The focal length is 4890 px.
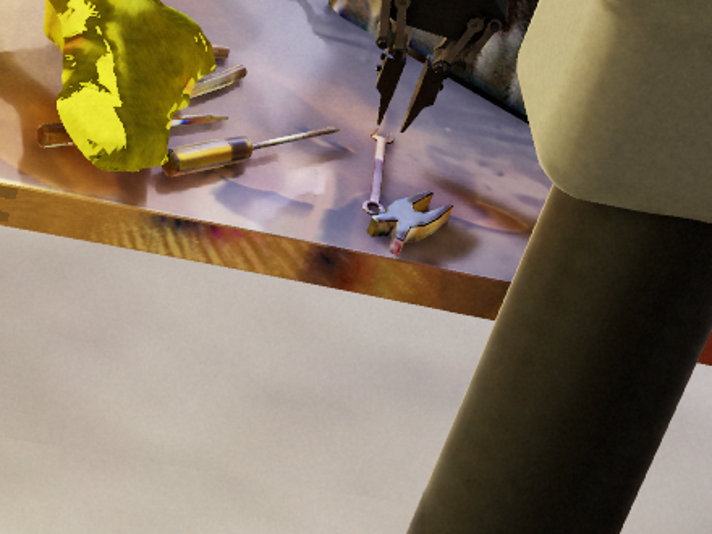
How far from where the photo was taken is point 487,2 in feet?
10.819

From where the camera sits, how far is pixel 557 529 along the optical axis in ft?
10.350

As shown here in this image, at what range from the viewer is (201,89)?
3.354 m

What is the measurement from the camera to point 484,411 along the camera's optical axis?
10.312 feet

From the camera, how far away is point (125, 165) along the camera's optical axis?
3.220m

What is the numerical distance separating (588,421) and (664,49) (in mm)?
296

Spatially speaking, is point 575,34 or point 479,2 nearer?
point 575,34

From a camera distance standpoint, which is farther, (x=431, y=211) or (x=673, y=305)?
(x=431, y=211)

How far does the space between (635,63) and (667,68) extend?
0.020 meters

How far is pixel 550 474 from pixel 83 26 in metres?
0.455

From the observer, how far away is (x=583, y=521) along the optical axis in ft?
10.355

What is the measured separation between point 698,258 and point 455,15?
0.349 m

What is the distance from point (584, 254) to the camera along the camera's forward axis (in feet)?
9.999

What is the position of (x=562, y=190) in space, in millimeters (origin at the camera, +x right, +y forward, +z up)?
(127, 3000, 47)

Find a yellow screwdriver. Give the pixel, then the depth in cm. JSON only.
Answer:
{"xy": [186, 164], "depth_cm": 326.5}

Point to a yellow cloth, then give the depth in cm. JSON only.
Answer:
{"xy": [101, 101], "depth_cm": 322.5}

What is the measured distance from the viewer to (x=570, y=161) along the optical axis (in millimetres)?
2972

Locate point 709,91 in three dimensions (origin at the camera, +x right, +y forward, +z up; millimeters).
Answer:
(213, 2942, 106)
